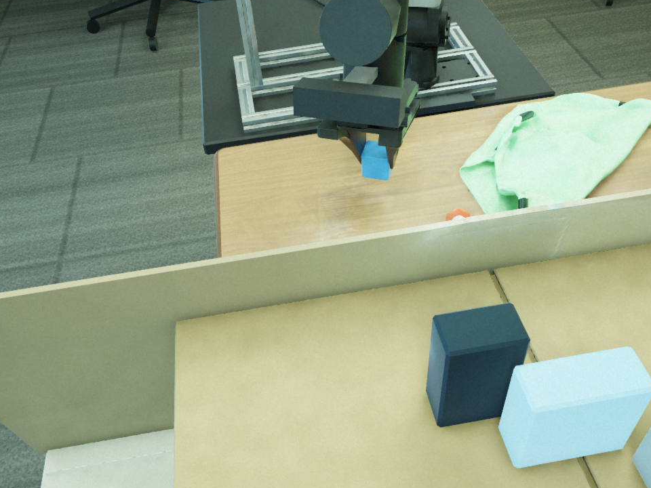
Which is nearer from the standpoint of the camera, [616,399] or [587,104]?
[616,399]

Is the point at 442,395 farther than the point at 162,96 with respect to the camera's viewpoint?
No

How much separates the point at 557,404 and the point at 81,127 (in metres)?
2.19

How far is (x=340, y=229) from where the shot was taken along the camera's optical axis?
677 mm

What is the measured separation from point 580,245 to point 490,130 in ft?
1.07

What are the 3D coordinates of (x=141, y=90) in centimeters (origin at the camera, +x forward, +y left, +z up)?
(237.3, 70.0, 58.4)

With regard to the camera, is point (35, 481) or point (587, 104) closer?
point (587, 104)

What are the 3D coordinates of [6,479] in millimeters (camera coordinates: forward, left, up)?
(1306, 667, -492)

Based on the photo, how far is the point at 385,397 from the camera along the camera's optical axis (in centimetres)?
42.2

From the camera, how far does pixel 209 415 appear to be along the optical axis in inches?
16.56

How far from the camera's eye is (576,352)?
438 millimetres

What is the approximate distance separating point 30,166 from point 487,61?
1638mm

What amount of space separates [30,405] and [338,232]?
13.26 inches

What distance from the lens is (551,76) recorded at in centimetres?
225.8

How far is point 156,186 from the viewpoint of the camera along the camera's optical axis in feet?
6.43

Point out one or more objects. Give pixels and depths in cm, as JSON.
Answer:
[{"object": "green cloth", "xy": [563, 175], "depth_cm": 68.8}, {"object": "light blue block", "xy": [603, 409], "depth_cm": 34.5}, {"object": "dark rectangular block", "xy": [457, 379], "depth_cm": 36.6}, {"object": "long thin panel", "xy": [69, 360], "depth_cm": 49.9}]

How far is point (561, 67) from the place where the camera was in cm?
229.9

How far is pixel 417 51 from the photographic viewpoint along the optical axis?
89.0 centimetres
